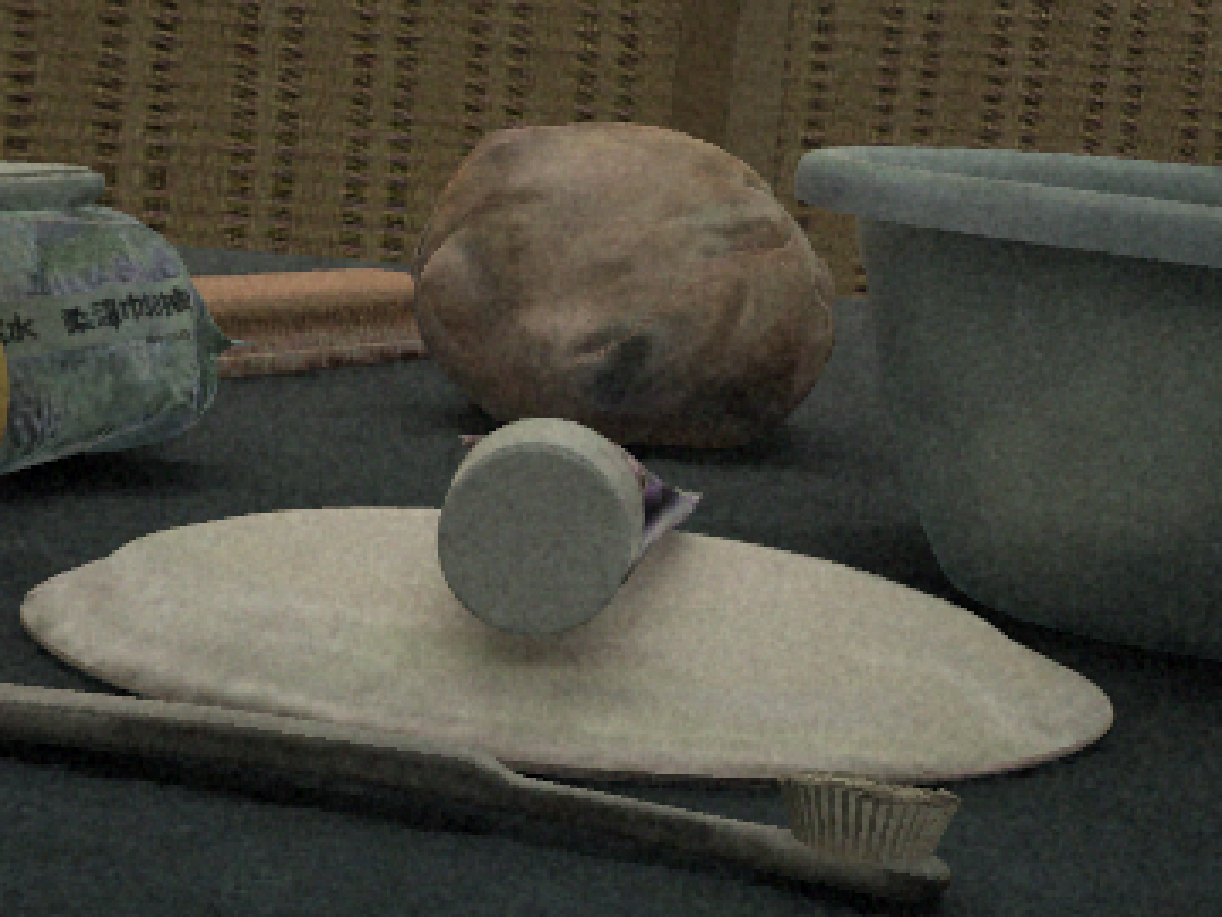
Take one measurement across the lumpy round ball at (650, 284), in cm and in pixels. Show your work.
Real size ≈ 12.5 cm
Edges: (411, 274), (834, 292)
Size in pixels = sqrt((834 - 411)^2 + (292 - 274)^2) = 423 px
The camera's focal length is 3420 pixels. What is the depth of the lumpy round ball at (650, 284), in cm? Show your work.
Distance = focal length * real size / size in pixels = 3420 * 12.5 / 423 = 101.1 cm
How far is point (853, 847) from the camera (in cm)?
49.9
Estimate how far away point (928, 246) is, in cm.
73.1
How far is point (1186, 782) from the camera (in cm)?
60.4
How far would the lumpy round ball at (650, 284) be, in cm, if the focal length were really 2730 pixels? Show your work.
Distance = focal length * real size / size in pixels = 2730 * 12.5 / 423 = 80.7 cm
